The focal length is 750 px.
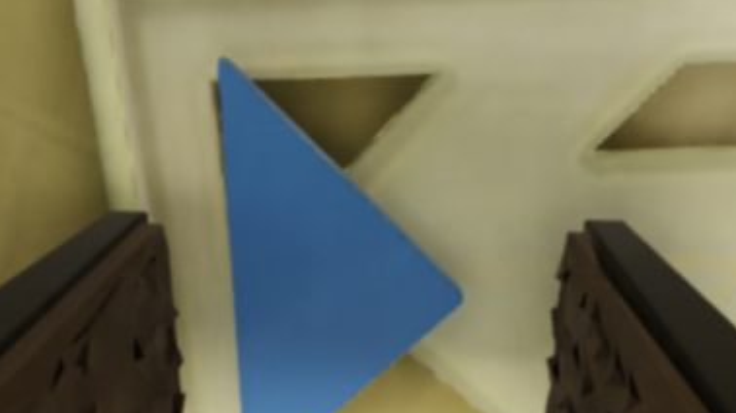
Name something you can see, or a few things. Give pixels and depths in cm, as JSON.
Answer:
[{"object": "blue small triangle", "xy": [296, 234], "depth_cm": 9.1}]

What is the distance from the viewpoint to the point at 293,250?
0.092 m

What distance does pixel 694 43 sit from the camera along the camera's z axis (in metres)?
0.086

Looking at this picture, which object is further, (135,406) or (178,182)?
(178,182)

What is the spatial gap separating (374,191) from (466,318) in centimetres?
2.1

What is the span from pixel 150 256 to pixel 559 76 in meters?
0.050

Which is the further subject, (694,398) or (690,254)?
(690,254)

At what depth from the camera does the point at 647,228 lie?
92 mm

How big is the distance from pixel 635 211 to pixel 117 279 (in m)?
0.061

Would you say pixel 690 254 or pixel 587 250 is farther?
pixel 690 254

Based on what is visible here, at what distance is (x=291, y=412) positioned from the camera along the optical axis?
98mm

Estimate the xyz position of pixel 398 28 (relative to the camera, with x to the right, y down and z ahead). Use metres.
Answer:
(0.003, -0.020, 0.087)

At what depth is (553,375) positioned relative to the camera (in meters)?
0.077

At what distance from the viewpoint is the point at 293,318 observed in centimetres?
9.4

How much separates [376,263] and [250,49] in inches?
1.15

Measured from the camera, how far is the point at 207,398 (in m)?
0.101

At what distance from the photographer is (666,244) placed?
92 mm

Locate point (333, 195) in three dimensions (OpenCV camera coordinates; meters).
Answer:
(-0.004, -0.001, 0.089)
